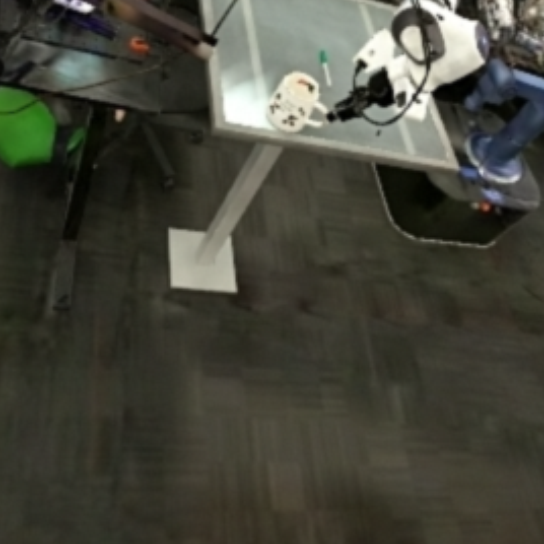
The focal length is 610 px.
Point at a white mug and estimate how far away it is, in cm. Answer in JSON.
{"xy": [295, 104], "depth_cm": 135.6}
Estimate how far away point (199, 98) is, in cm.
227.3
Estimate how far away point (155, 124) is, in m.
2.65
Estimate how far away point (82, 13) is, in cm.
139.0
